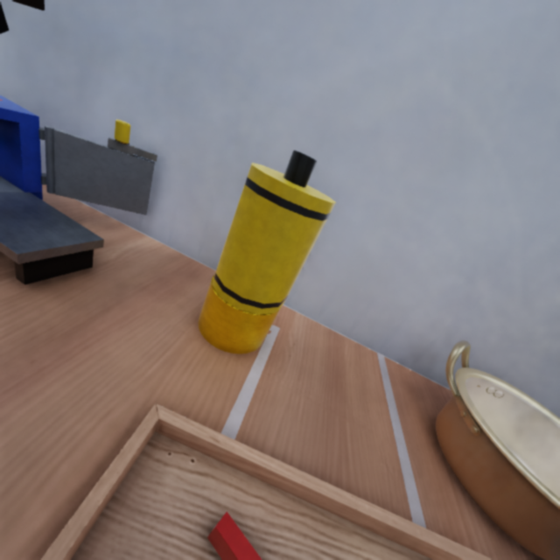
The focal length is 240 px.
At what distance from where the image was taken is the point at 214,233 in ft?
1.171

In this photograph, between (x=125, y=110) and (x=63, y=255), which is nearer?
(x=63, y=255)

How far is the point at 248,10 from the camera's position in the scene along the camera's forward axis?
25.2cm

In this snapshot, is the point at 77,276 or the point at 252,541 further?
the point at 77,276

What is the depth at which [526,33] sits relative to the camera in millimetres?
214

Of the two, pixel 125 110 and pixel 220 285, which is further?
pixel 125 110

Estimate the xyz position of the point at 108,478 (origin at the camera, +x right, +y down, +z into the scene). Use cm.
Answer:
(-8.7, 10.0, 12.2)

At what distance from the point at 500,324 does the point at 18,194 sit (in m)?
0.594

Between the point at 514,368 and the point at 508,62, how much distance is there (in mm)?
357

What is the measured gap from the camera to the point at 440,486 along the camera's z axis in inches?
8.73

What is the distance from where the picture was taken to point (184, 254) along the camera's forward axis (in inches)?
15.03

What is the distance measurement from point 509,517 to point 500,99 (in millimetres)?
373

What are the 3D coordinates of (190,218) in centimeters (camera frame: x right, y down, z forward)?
(-13.2, -9.1, 35.7)

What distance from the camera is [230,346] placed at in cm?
24.7

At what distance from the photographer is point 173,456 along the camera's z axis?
0.153m

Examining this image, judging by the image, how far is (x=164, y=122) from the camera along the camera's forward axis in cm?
31.4

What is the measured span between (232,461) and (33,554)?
0.095 metres
